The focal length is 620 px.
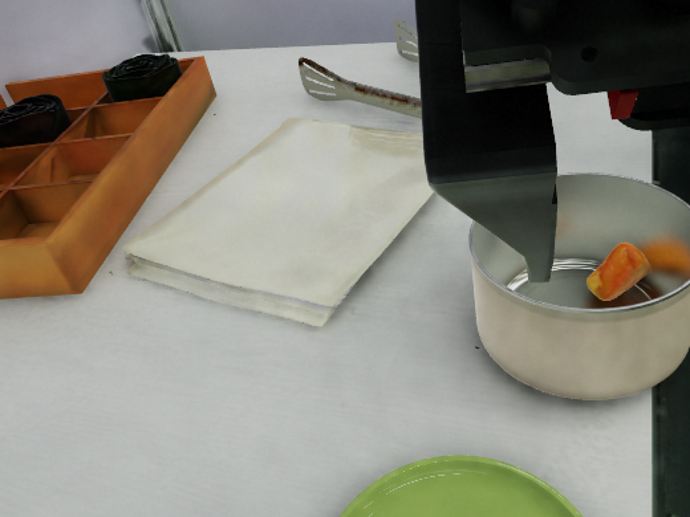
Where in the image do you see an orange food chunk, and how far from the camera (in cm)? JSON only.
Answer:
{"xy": [628, 269], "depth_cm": 32.9}

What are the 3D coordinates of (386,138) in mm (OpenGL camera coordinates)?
(37, 106, -547)

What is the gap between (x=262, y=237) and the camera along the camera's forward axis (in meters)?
0.463

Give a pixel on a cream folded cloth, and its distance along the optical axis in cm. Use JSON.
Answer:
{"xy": [301, 212], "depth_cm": 47.9}

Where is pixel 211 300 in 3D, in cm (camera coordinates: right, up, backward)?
(-9.1, -2.8, -43.1)

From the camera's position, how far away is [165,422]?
356 mm

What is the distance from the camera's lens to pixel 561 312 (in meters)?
0.275

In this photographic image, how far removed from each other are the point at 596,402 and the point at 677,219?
0.105m

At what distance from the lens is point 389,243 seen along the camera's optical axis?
1.402 ft

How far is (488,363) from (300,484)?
0.119 m

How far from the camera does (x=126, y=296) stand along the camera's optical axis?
457 millimetres

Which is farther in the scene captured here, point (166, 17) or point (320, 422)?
point (166, 17)

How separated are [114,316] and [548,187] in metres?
0.389

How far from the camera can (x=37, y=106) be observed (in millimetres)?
627

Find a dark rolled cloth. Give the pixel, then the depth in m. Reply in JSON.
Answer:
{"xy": [141, 80], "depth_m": 0.647}

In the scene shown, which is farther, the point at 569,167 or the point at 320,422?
the point at 569,167

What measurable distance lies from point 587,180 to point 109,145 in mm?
435

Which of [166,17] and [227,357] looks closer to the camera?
[227,357]

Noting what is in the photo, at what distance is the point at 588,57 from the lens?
86 millimetres

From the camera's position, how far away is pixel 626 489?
27.2cm
